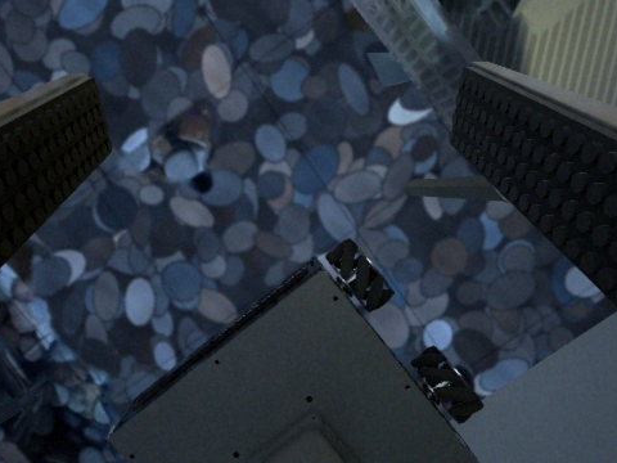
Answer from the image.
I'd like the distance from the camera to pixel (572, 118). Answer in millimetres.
70 millimetres
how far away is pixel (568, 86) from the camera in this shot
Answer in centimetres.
54.4 centimetres
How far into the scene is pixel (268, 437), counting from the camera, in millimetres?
843 millimetres
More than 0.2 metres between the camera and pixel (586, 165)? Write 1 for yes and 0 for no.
0
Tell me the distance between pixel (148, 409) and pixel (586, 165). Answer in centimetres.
91.3 centimetres
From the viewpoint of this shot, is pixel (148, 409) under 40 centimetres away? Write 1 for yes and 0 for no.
0
